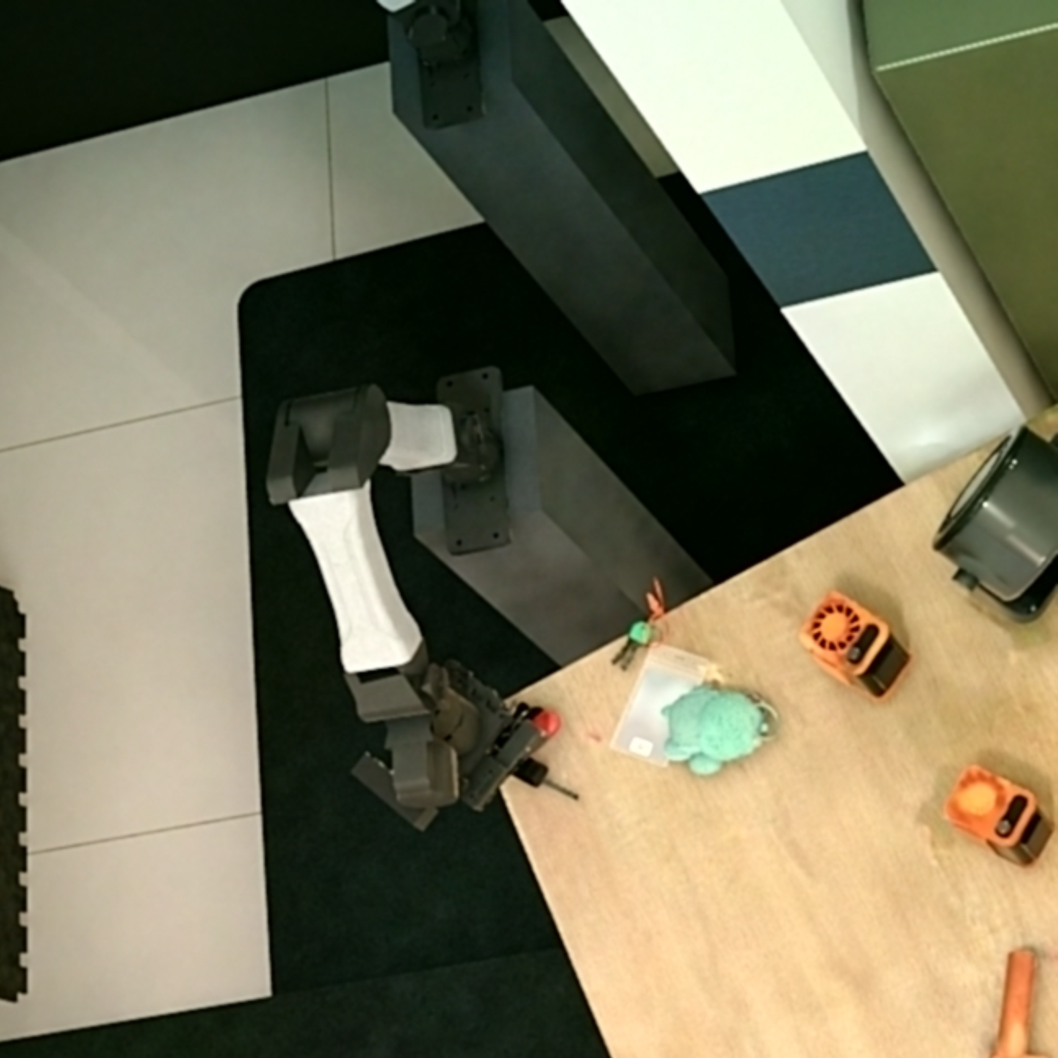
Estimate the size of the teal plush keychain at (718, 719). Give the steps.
True size ≈ 11.3 cm
Edge pixels: (664, 748), (765, 695)
Apparent size = √((765 - 664)² + (748 - 695)²) = 114 px
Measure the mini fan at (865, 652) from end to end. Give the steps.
True size ≈ 10.9 cm
Edge pixels: (811, 616), (901, 676)
Apparent size = √((901 - 811)² + (676 - 616)²) = 108 px
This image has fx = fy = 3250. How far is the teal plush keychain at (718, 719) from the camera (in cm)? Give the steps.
Depth = focal length × true size / apparent size = 3250 × 11.3 / 114 = 322.1 cm
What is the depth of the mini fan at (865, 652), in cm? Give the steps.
Depth = focal length × true size / apparent size = 3250 × 10.9 / 108 = 328.0 cm
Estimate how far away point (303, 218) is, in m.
4.55
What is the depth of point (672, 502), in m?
4.18
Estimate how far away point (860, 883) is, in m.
3.12
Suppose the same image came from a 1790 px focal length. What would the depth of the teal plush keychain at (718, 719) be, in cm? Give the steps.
Depth = focal length × true size / apparent size = 1790 × 11.3 / 114 = 177.4 cm
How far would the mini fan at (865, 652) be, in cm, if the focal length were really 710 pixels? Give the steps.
Depth = focal length × true size / apparent size = 710 × 10.9 / 108 = 71.7 cm
